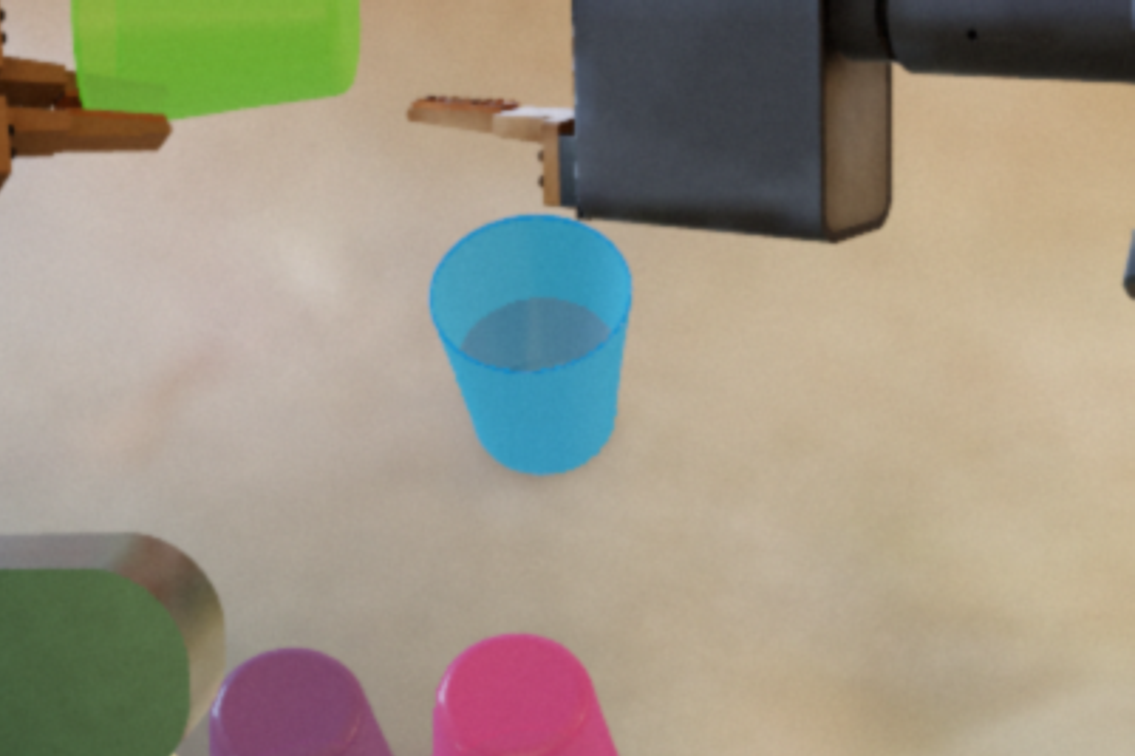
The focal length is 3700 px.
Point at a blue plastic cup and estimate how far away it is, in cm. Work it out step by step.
Location: (550, 349)
Edge pixels: (530, 215), (530, 472)
Size in pixels = 472 − 215 = 257 px
Physical size ≈ 10.2 cm
Depth = focal length × physical size ÷ size in pixels = 3700 × 10.2 ÷ 257 = 146.8 cm
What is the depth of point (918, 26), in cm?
108.5
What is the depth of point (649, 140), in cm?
114.0
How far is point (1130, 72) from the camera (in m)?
1.058
